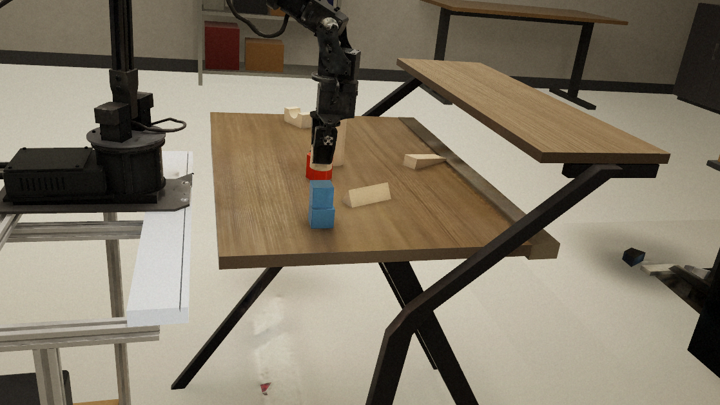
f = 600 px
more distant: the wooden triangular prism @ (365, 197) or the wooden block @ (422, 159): The wooden block
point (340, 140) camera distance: 102.1 centimetres
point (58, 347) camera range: 62.1 centimetres
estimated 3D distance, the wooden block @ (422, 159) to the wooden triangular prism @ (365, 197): 20.9 centimetres
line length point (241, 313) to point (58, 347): 87.8 centimetres
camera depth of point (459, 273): 78.9 centimetres
